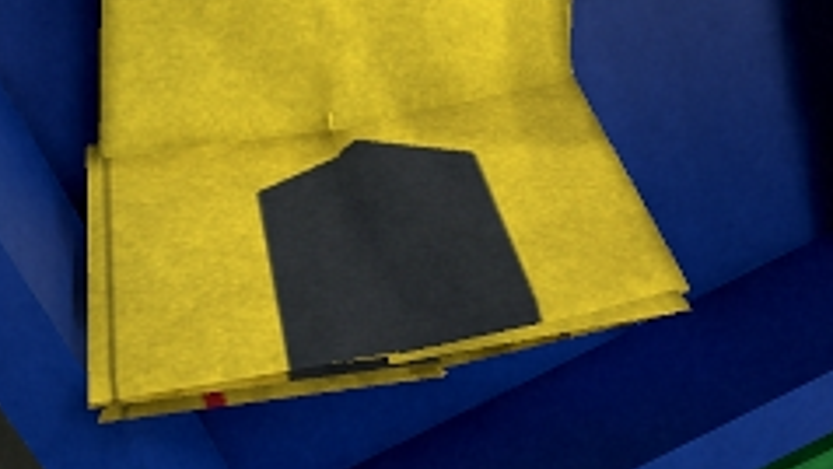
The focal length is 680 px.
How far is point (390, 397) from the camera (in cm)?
26.6
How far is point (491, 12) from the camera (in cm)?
20.9
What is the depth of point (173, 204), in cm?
19.1
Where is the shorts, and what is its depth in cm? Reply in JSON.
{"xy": [281, 5], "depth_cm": 19.9}
